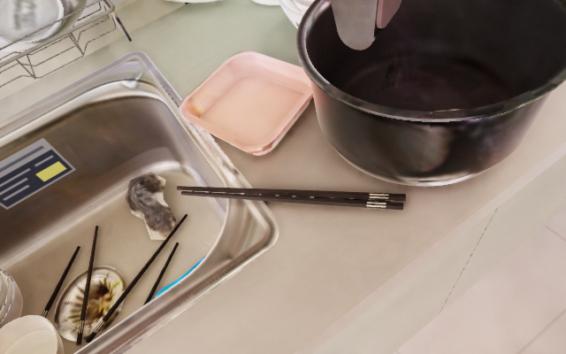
Please identify which of the chopstick at (x=279, y=191) and the dark grey crumpled scrap at (x=143, y=199) is nearest the camera.
The chopstick
what depth is the spot at (x=370, y=245) at
A rough figure will do.
Approx. 0.34 m
Tell me how far into the scene the pink tray at (x=268, y=92) sits, measured from the camera. A rough figure will do.
Approx. 0.49 m
Give the depth of the spot at (x=532, y=108) relative to the camera. A rough figure will do.
Approx. 0.29 m
Depth of the wire dish rack at (x=109, y=11) from the viewer? A rough figure will do.
Approx. 0.49 m
